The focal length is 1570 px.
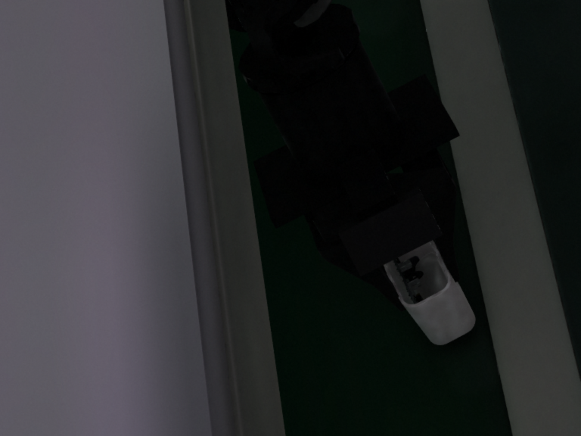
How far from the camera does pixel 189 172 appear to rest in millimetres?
419

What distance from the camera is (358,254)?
715 mm

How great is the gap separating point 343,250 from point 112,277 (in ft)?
1.287

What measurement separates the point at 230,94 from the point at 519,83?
0.485 meters

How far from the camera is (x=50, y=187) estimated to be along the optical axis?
426 mm

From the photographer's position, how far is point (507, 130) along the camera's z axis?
0.926 metres

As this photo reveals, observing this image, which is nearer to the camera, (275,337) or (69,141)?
(69,141)

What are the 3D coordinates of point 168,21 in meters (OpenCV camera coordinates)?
(-0.035, -0.056, 0.444)

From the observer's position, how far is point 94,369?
392 mm

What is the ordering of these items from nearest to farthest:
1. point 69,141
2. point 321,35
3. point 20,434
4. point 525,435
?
point 20,434 → point 69,141 → point 321,35 → point 525,435

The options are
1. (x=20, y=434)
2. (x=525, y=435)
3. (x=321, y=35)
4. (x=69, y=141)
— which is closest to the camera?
(x=20, y=434)

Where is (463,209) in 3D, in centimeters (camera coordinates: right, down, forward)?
(10.1, -0.5, 91.7)

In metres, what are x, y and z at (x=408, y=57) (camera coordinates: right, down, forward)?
(0.074, -0.101, 0.985)

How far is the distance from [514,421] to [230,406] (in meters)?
0.466

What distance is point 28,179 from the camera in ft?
1.410

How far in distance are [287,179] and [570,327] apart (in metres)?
0.180

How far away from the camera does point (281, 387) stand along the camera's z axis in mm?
899

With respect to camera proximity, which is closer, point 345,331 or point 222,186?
point 222,186

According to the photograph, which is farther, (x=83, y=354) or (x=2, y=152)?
(x=2, y=152)

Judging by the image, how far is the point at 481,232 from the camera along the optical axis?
2.947 feet

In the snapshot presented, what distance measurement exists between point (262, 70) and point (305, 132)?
3.7cm

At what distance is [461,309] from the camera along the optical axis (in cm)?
84.9

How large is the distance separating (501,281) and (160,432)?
0.524m
